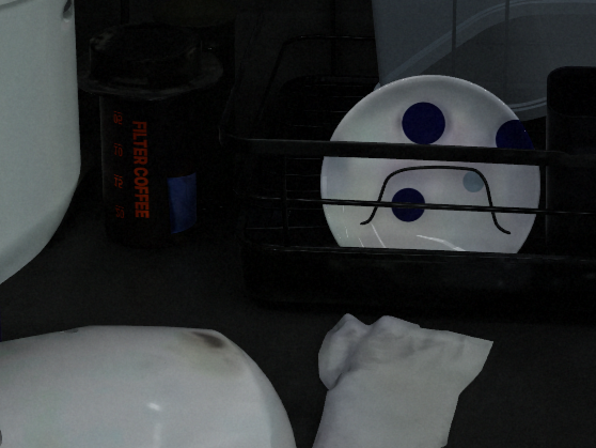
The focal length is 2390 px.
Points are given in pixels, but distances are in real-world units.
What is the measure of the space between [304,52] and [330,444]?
48.3cm

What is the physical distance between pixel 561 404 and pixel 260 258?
21.8 centimetres

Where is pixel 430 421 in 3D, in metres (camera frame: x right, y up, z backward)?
(0.077, -0.115, -1.384)

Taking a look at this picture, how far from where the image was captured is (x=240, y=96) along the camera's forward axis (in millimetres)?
1776

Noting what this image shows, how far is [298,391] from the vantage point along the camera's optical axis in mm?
1428

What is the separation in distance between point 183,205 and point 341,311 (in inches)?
5.80

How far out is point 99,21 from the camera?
174.9 centimetres

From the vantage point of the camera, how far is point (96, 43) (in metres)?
1.57

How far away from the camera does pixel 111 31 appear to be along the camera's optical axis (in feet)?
5.22

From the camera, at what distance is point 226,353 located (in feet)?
2.73

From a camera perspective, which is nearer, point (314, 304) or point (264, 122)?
point (314, 304)

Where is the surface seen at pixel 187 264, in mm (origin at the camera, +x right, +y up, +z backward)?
(-73, -27, -1584)

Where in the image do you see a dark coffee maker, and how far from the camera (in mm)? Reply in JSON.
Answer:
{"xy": [128, 81], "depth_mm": 1546}

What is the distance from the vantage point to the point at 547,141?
1446 millimetres

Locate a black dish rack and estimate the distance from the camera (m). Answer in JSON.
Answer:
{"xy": [276, 206], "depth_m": 1.630}

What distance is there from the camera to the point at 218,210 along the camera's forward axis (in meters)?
1.66

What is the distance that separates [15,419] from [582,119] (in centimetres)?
69.9

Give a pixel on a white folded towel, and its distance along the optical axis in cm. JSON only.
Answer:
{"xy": [369, 367], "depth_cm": 142.9}

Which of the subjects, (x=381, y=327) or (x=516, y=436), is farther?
(x=381, y=327)
